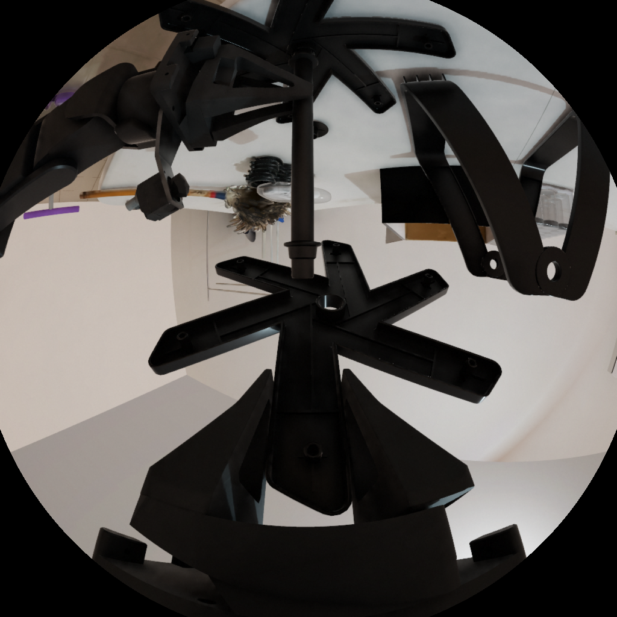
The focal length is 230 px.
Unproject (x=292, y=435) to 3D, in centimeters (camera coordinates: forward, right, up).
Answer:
(9.7, -0.8, -6.0)

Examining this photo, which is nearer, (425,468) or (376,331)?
(425,468)

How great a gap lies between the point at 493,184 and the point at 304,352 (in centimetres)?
20.6

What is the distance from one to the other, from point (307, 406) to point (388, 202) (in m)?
0.439

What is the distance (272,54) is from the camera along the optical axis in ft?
0.365

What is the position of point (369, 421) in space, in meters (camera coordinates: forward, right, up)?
(0.063, 0.019, -0.035)

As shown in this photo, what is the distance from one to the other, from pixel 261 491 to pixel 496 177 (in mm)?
262

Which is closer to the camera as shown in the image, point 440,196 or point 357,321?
point 357,321

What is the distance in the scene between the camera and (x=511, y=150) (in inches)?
7.81

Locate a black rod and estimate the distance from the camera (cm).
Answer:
(302, 123), 12.2 cm

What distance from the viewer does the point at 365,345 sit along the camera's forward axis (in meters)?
0.144

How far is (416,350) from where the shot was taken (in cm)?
13.9

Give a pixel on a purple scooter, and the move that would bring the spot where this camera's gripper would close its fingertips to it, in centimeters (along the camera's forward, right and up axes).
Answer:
[72,208], offset (38.2, -95.0, 43.8)

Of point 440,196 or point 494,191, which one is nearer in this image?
point 494,191

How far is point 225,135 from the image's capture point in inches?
5.38

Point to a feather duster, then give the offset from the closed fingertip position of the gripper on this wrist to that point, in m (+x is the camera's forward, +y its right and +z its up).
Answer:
(264,210), offset (0.432, -0.112, 0.286)

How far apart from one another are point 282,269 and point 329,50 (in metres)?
0.226

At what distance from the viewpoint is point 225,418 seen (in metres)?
0.063

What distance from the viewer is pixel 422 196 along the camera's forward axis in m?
0.374

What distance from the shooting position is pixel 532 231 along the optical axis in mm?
119
